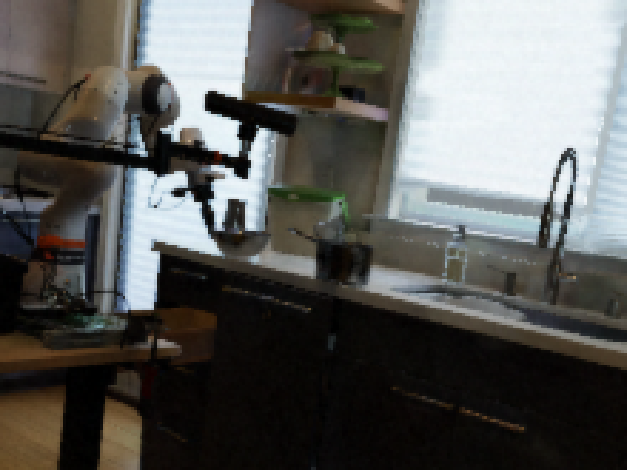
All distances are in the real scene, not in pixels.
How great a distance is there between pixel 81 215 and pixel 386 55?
1360 mm

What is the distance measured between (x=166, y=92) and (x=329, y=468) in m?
1.11

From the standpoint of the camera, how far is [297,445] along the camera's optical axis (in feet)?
7.14

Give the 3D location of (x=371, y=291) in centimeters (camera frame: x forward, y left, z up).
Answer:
(208.5, -15.5, -15.5)

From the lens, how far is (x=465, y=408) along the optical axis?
6.257ft

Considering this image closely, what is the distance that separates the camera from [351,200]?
2909mm

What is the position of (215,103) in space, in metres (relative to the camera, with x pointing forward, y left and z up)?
(1.464, 0.178, 0.230)

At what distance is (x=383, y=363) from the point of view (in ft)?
6.79

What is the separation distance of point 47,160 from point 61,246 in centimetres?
20.0

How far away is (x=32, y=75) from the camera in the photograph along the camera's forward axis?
378.5 cm

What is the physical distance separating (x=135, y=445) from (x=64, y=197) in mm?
1617

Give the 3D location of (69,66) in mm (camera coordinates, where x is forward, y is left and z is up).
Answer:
(3946, 1181, 795)

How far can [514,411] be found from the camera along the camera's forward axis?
1.84 metres

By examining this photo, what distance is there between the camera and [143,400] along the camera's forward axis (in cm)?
179.7

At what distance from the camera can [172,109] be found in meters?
2.27

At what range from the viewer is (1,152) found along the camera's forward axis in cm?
405.5
